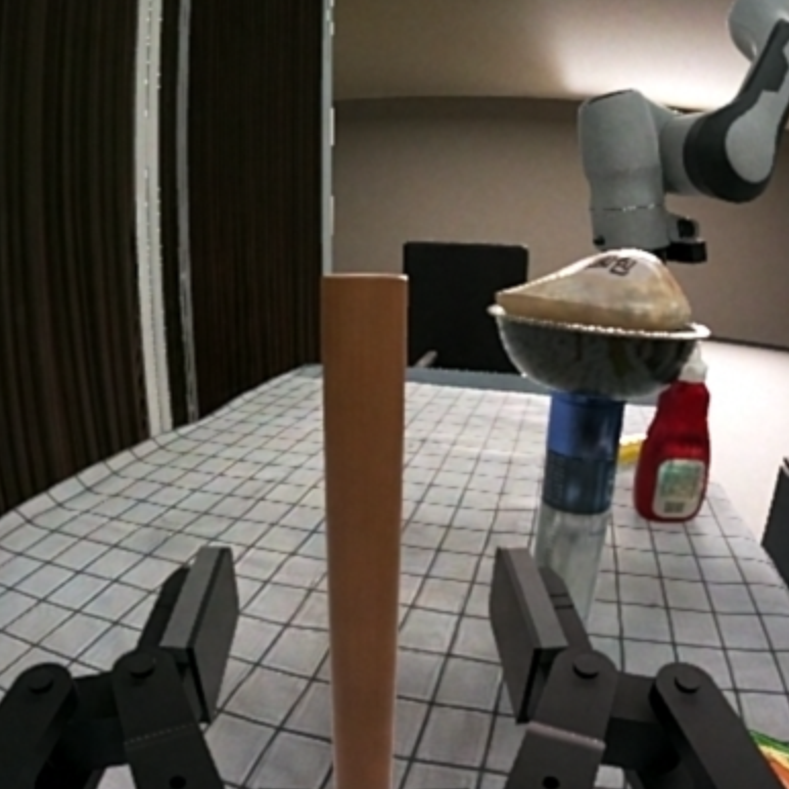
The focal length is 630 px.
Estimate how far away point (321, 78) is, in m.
1.417
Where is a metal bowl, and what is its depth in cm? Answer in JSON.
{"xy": [616, 366], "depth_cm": 29.8}
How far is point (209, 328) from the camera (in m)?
1.355
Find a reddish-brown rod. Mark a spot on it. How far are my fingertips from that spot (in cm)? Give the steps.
Where the fingertips would meet: at (363, 582), depth ≈ 14.6 cm
Reddish-brown rod: at (354, 667), depth ≈ 21.9 cm
Forward = object depth - fingertip depth = 21.9 - 14.6 = 7.3 cm
Right of the fingertips ≈ -0.3 cm
Down from the fingertips ≈ 4.4 cm
Total distance = √(forward² + right² + down²) = √(7.3² + (-0.3)² + 4.4²) = 8.5 cm
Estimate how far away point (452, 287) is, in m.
1.953
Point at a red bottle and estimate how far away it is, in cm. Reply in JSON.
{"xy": [685, 465], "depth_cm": 53.4}
